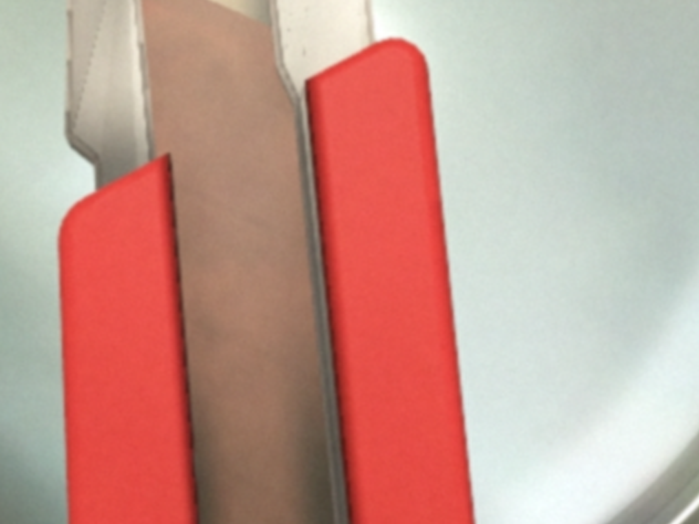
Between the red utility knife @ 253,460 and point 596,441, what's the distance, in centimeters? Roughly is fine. 8 centimeters
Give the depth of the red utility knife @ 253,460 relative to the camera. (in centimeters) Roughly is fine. 12 centimeters
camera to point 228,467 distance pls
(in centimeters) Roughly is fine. 12 centimeters
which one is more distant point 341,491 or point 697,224 Point 697,224
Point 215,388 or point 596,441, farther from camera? Point 596,441
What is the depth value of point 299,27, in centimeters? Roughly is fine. 12 centimeters
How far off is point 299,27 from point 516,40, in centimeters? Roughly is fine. 8 centimeters
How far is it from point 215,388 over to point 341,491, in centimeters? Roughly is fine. 1 centimeter
